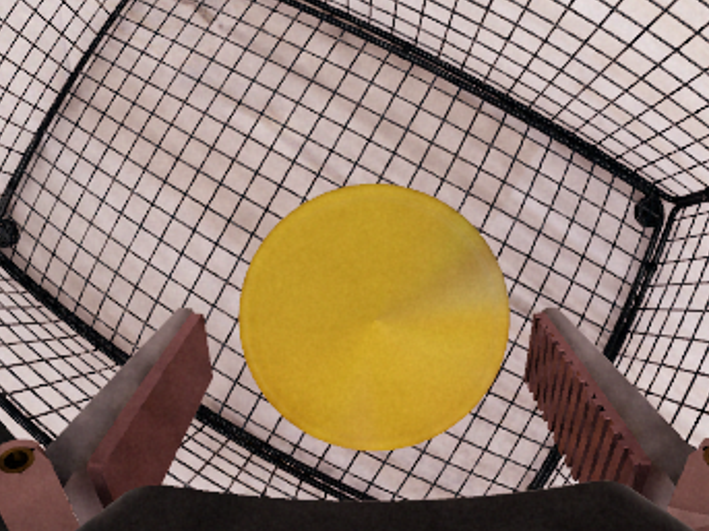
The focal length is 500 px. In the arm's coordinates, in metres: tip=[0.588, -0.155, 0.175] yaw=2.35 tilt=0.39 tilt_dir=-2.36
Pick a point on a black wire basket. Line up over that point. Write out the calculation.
Black wire basket: pixel (645, 211)
Where the gripper would land: (367, 306)
Error right in the image ≈ 0.141 m
Error up in the image ≈ 0.042 m
Image right, in the arm's axes = (cos(yaw), sin(yaw)) = (cos(2.35), sin(2.35)) = (-0.703, 0.711)
Image up, in the arm's axes = (-sin(yaw), cos(yaw)) = (-0.711, -0.703)
Move = error right * image right + error up * image up = 0.141 * (-0.703, 0.711) + 0.042 * (-0.711, -0.703) = (-0.129, 0.071) m
Target = tip + move = (0.588, -0.155) + (-0.129, 0.071) = (0.459, -0.084) m
Distance to move = sqrt((-0.129)^2 + 0.071^2) = 0.147 m
Lined up to begin with (within 0.02 m)? 0.147 >= 0.02, so no
